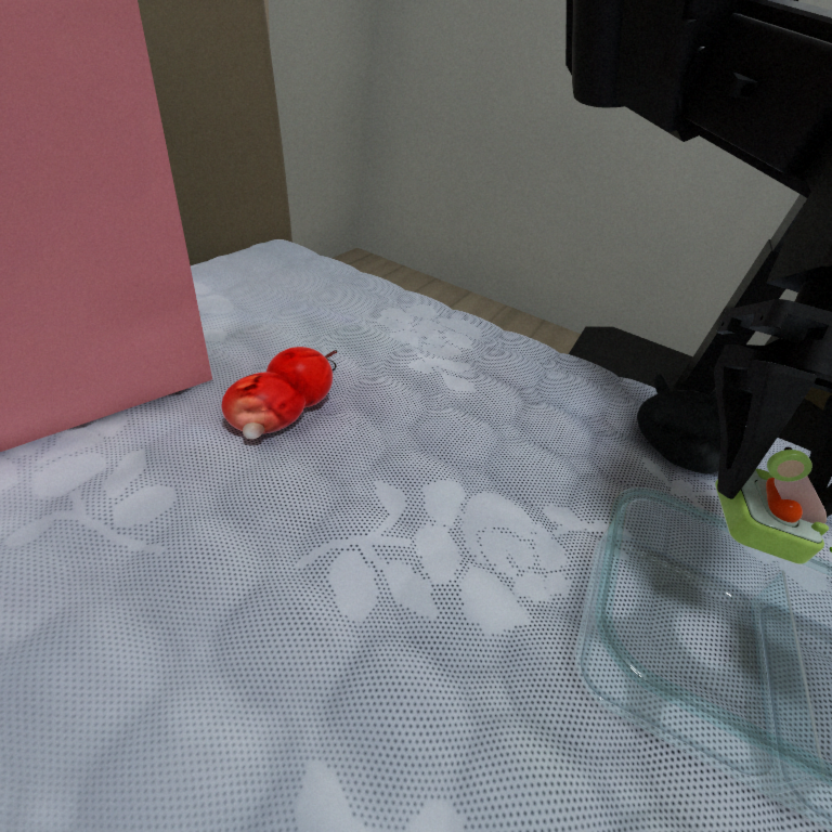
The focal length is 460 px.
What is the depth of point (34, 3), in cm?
22.2
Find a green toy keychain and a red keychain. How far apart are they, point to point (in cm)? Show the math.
Green toy keychain: pixel (783, 502), depth ≈ 24.0 cm
Red keychain: pixel (245, 405), depth ≈ 34.3 cm
Gap in the image plane ≈ 32.0 cm
Depth gap = 34.3 − 24.0 = 10.3 cm
Distance = √(gap in the image plane² + depth gap²) = √(32.0² + 10.3²) = 33.6 cm
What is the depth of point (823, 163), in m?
0.271
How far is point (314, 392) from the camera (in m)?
0.380
